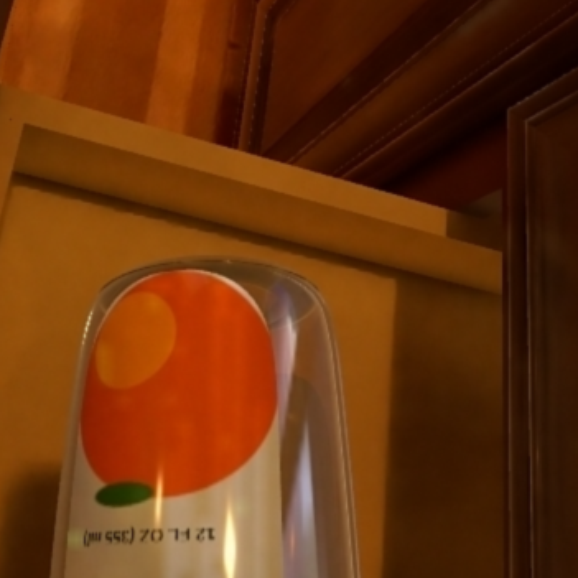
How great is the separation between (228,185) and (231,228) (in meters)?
0.058

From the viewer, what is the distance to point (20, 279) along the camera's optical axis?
36.6cm

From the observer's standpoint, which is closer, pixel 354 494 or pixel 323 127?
pixel 354 494

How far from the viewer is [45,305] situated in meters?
0.369

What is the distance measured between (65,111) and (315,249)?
17.2 centimetres

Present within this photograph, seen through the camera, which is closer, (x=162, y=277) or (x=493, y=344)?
(x=162, y=277)

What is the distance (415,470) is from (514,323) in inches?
5.52

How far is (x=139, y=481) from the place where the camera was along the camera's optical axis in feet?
0.432

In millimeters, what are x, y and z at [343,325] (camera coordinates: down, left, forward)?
(20, -30, 439)

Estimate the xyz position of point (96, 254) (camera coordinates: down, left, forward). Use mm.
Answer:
(-18, 101, 385)

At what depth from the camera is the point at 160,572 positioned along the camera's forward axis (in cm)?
12.6

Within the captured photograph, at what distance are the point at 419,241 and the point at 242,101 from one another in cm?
41.4

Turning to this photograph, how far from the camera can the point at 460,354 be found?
1.539 feet

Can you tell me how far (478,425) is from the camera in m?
0.464

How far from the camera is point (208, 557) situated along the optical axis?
126 mm

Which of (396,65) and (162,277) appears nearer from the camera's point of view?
(162,277)

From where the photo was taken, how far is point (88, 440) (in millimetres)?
141
